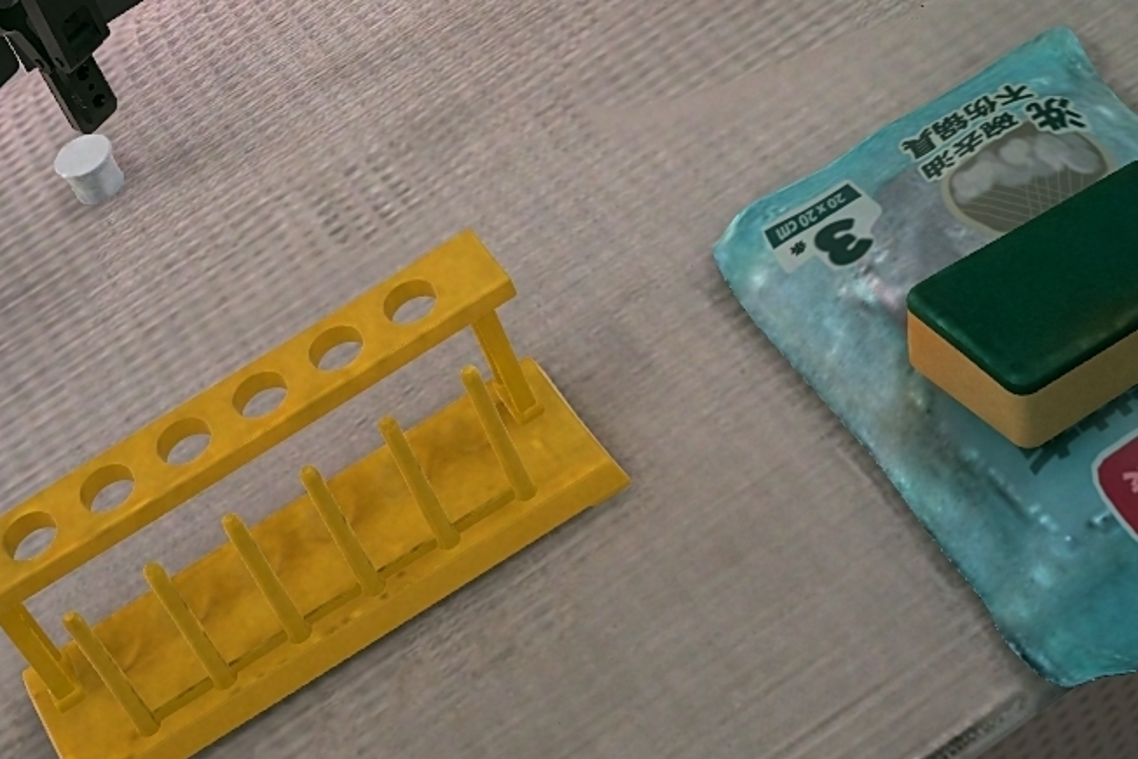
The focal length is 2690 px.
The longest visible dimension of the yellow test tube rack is 22cm.
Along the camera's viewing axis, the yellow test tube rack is 100cm out.
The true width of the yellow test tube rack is 11cm.
